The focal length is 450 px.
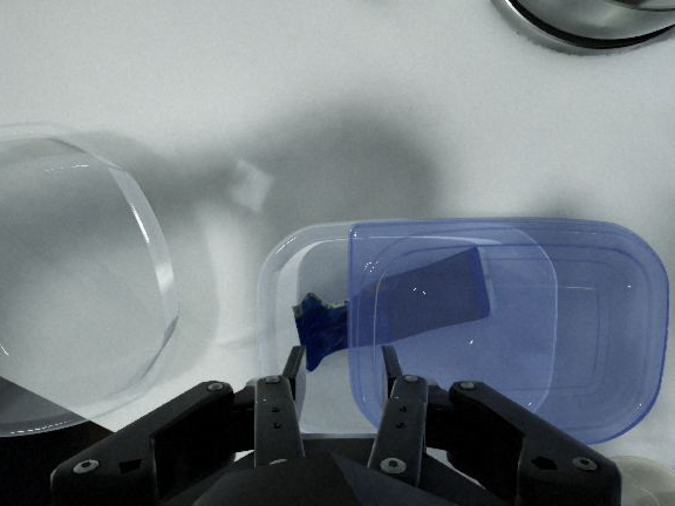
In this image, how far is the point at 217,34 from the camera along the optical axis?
0.278 m

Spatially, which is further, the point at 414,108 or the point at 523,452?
the point at 414,108

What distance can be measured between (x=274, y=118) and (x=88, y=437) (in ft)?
3.828

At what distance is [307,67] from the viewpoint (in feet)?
0.918

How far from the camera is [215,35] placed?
0.278 metres

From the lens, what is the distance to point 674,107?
27.9 centimetres

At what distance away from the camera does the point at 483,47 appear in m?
0.276

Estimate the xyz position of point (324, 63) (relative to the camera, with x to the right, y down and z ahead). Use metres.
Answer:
(-0.008, -0.116, 0.279)

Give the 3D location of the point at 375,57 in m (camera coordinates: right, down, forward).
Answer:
(0.023, -0.120, 0.278)

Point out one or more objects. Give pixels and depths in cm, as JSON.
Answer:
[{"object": "clear container", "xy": [33, 296], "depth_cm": 30.2}]

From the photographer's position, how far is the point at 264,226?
0.294m

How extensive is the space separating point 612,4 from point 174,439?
257 millimetres

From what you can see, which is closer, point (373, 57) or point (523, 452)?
point (523, 452)

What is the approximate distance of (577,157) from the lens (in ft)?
0.933

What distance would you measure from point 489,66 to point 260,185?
0.160 m

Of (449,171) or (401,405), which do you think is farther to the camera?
(449,171)

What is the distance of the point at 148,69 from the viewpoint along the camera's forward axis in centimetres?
28.2

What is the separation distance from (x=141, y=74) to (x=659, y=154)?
32.8cm
